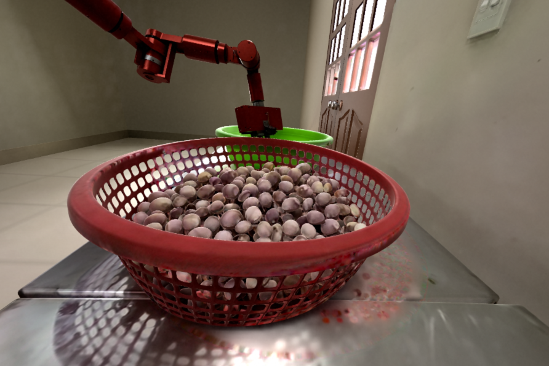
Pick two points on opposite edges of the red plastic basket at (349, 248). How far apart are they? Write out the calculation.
Actual size ≈ 23.9 cm
Opposite edges: (78, 231), (403, 231)
Size in the image = 403 − 78 = 325 px
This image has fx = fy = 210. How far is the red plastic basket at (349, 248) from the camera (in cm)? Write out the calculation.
Depth = focal length × actual size / size in the image = 210 × 23.9 / 325 = 15.4 cm
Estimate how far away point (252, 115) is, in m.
0.646
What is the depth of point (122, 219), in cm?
14.9
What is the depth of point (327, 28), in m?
1.931
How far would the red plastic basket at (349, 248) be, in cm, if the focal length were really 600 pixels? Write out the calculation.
Depth = focal length × actual size / size in the image = 600 × 23.9 / 325 = 44.1 cm
